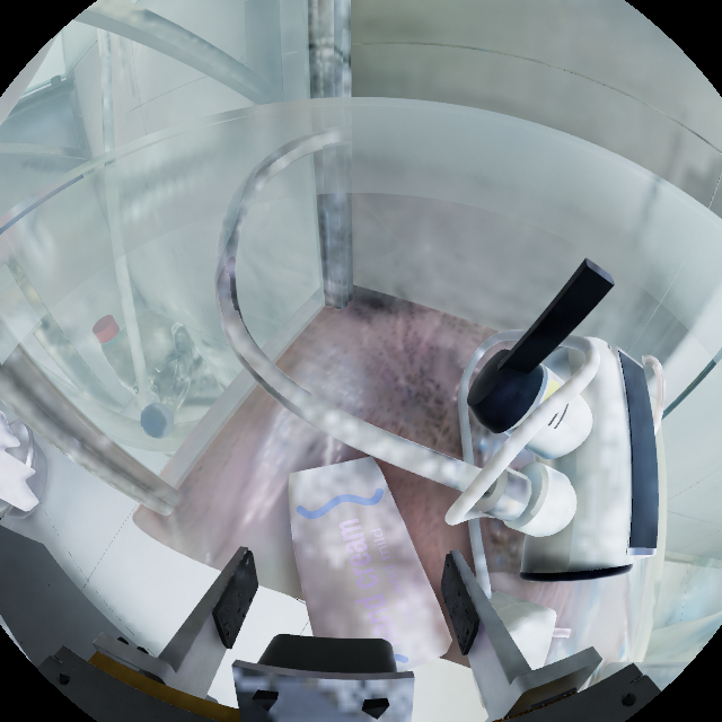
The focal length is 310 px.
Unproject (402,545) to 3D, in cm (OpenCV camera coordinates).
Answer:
(2.1, 9.4, 13.7)

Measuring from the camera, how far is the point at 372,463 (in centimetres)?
16.8

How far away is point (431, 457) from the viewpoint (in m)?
0.127

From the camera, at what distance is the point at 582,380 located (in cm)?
9.4

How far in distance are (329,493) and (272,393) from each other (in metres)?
0.062

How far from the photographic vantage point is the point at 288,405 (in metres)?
0.140

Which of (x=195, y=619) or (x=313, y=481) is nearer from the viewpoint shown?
(x=195, y=619)

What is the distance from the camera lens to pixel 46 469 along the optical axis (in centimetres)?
50.2

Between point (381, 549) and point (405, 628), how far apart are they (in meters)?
0.044

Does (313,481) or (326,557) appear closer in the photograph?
(326,557)

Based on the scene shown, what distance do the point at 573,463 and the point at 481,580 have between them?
0.082 metres

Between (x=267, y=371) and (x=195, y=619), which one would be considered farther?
(x=267, y=371)

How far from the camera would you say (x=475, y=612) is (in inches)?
3.02

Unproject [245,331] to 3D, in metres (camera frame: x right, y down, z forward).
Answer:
(-0.061, -0.016, 0.154)

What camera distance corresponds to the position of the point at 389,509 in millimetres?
151

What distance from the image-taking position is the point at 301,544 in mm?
136

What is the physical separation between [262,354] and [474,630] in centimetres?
15.1
